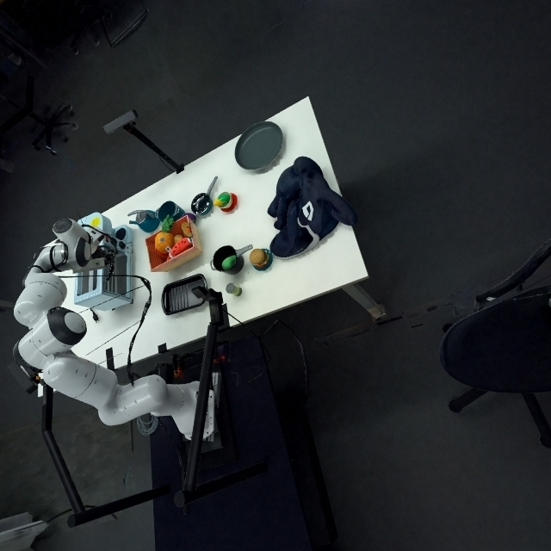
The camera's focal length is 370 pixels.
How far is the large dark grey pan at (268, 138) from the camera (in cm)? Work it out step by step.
True span ~ 25.4 cm
Opposite edges: (239, 165), (278, 126)
Span in pixels = sqrt((278 - 239)**2 + (165 - 126)**2) = 55 px
Depth = focal length * true span / span in pixels = 370 * 25.4 / 55 = 170.9 cm
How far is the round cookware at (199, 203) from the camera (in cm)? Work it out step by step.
True span ~ 11.1 cm
Opposite edges: (192, 211), (208, 195)
Span in pixels = sqrt((208 - 192)**2 + (211 - 195)**2) = 23 px
Depth = focal length * true span / span in pixels = 370 * 11.1 / 23 = 178.6 cm
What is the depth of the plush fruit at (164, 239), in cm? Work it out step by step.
True span ~ 16.1 cm
Opposite edges: (164, 218), (164, 252)
Span in pixels = 252 - 218 = 34 px
Depth = focal length * true span / span in pixels = 370 * 16.1 / 34 = 175.2 cm
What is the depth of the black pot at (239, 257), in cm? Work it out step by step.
True span ~ 12.9 cm
Opposite edges: (217, 249), (244, 263)
Span in pixels = sqrt((244 - 217)**2 + (263 - 249)**2) = 30 px
Depth = focal length * true span / span in pixels = 370 * 12.9 / 30 = 159.1 cm
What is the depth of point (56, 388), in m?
1.018
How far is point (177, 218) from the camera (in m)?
1.771
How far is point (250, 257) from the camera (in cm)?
150.3
